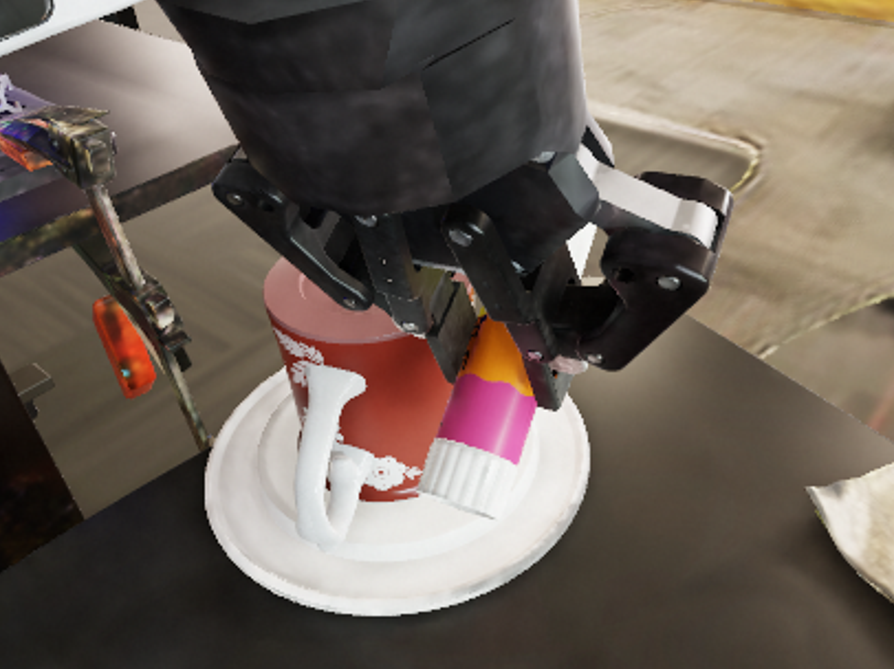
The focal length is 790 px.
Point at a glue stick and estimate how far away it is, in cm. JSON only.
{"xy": [472, 458], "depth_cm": 25.1}
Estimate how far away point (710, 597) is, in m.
0.334
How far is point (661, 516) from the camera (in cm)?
36.9
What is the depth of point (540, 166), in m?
0.164
